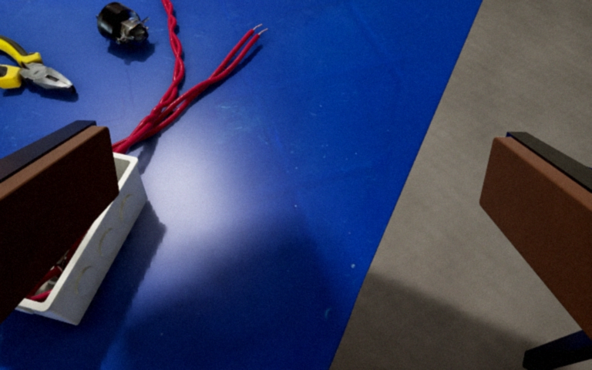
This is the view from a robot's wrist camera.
**Could you estimate how far the red twisted wires at (145, 132) is from the camera in inches? Number only.**
13.7

**Could you estimate how far the point at (526, 257) is from the camera in inches? Number only.**
2.7

**Could you estimate how far the black plug at (129, 23) is from the camera in inches? Number only.**
16.2

**Could you estimate how far the point at (517, 47) is from the camera in inches? Number only.**
64.6

**Could you estimate how far the point at (514, 333) is from the camera in inches? Number only.**
39.8

